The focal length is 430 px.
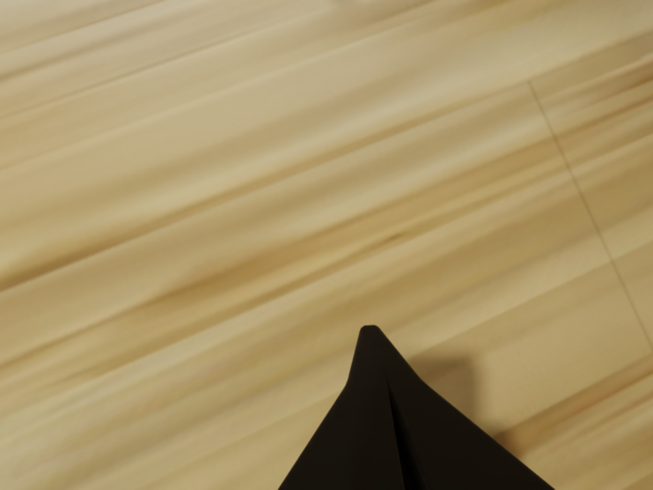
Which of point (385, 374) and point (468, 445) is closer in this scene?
point (468, 445)

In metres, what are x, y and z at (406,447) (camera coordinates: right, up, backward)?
(0.013, -0.033, -0.070)

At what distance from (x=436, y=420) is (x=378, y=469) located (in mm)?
16

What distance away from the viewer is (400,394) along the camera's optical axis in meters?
0.081

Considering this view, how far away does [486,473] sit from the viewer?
60 mm

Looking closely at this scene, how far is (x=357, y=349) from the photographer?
103 millimetres

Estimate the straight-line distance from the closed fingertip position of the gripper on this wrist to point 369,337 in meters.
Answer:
0.015

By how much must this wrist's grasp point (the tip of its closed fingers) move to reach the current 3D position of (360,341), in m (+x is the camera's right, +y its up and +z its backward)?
(-0.004, 0.004, 0.016)

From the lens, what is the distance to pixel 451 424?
2.81 inches

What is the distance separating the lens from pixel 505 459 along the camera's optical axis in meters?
0.063

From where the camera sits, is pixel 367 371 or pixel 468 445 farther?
pixel 367 371

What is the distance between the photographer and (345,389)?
8.3cm

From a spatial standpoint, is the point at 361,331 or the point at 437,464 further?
the point at 361,331

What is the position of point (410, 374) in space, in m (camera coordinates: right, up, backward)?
(0.017, -0.027, -0.089)

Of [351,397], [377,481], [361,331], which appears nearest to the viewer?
[377,481]

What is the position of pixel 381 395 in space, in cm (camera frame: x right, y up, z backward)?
(1.0, -2.8, -8.1)

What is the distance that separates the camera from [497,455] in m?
0.064

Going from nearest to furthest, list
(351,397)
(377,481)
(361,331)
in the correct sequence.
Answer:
(377,481)
(351,397)
(361,331)

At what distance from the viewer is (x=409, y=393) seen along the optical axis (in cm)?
8.1

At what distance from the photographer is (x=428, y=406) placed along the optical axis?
7.7 centimetres
